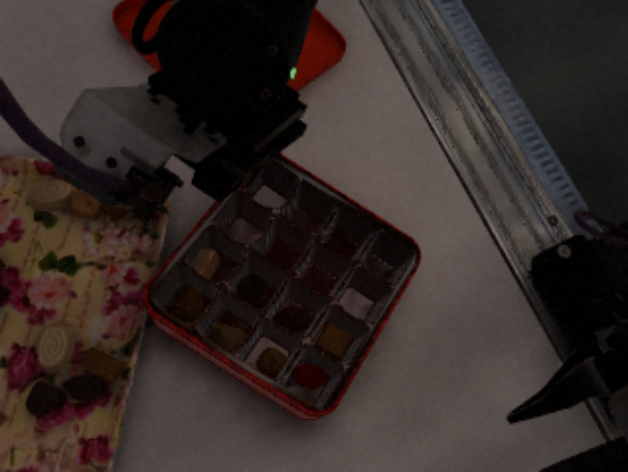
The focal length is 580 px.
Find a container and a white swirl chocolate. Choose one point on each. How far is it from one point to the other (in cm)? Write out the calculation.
Container: pixel (305, 234), depth ≈ 53.0 cm
White swirl chocolate: pixel (54, 354), depth ≈ 47.5 cm
Offset across the image ≈ 22.3 cm
Depth offset = 53.0 − 47.5 = 5.5 cm
Straight-line distance = √(offset across the image² + depth offset²) = √(22.3² + 5.5²) = 23.0 cm
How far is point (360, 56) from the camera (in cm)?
67.0
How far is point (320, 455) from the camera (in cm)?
51.3
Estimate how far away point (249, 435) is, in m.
0.506
